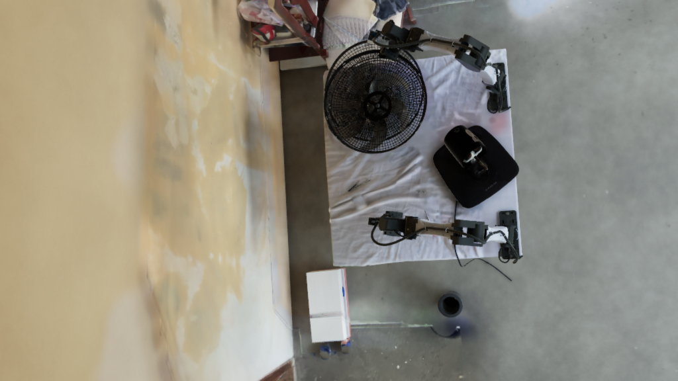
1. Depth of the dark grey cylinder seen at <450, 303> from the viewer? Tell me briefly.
It's roughly 331 centimeters from the lens.
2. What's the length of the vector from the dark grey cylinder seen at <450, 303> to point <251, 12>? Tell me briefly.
Somewhere around 185 centimeters.
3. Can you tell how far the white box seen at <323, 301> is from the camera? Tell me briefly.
Roughly 330 centimeters.
